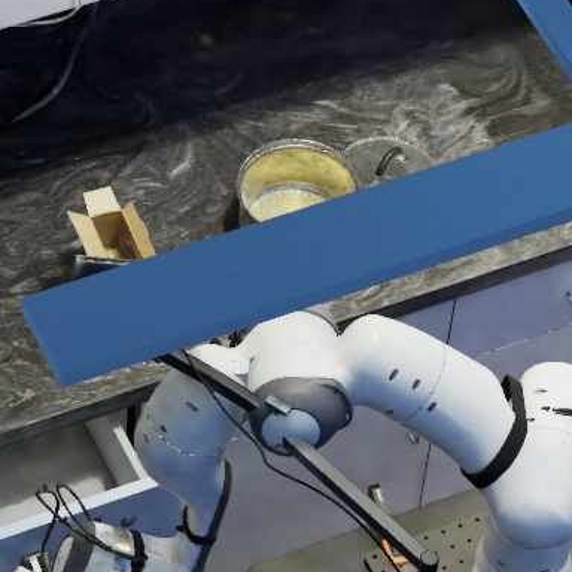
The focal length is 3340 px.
Estimate the camera's range to the steel pot at 267,164. Give it in centimeters. Roughly is fine.

roughly 469 cm

Estimate the camera's range to pixel 466,545. Give it in centimeters. Roughly is fine.

roughly 436 cm

Estimate the camera's range to pixel 248,444. Give it in centimeters. Roughly is fine.

roughly 476 cm

Estimate the camera's range to pixel 30,134. Give it in centimeters. Roughly is fine.

roughly 478 cm

